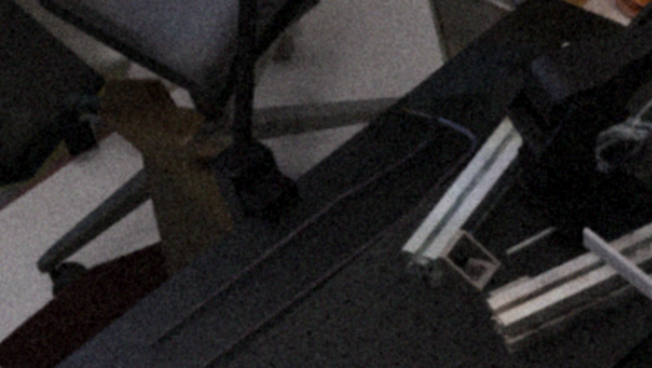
**Give me the depth of pixel [245, 106]. (Unit: m)**
1.70

**What depth does the camera see pixel [178, 33] at, in m?**
2.37

**which of pixel [321, 118] and pixel [118, 303] does the camera see from farther away**
pixel [321, 118]

